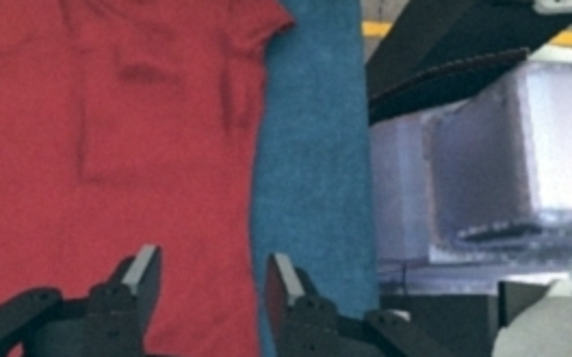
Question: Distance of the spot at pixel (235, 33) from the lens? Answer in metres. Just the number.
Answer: 0.455

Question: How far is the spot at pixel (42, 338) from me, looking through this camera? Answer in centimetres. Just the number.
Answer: 8.9

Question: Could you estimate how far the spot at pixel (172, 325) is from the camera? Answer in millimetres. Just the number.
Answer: 356

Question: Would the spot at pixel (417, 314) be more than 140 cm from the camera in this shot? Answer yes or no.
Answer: no

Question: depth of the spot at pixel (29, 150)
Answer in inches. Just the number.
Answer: 14.9

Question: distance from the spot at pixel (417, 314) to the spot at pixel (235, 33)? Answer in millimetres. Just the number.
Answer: 438

